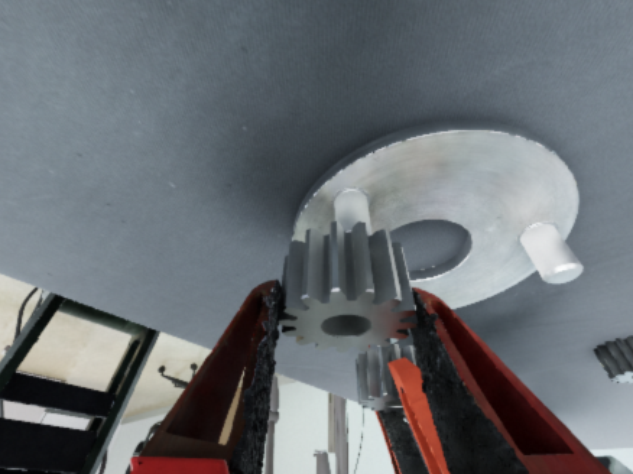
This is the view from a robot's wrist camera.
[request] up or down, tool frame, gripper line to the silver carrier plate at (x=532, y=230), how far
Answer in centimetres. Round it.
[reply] Up by 1 centimeter
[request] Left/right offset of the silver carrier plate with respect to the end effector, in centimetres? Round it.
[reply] Right by 9 centimeters
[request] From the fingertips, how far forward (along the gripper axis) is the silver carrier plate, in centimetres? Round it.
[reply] 4 centimeters
